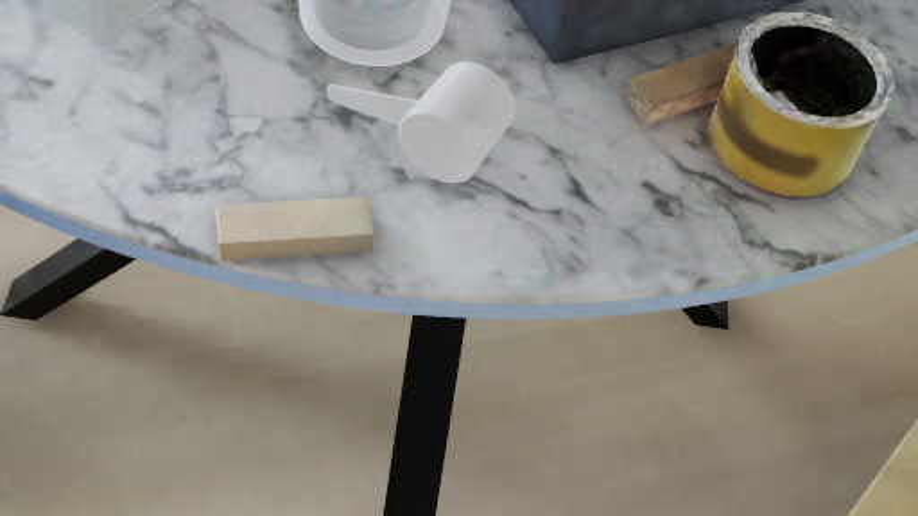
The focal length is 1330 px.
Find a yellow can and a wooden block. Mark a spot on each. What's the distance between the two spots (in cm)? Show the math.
Yellow can: pixel (759, 131), depth ≈ 70.0 cm
Wooden block: pixel (269, 221), depth ≈ 65.7 cm
Gap across the image ≈ 25.6 cm
Depth gap = 70.0 − 65.7 = 4.3 cm
Straight-line distance = √(gap across the image² + depth gap²) = √(25.6² + 4.3²) = 26.0 cm
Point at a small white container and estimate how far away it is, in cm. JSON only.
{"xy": [447, 149], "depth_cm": 68.4}
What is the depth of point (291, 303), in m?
1.553
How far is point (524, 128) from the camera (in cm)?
73.7
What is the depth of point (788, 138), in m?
0.692
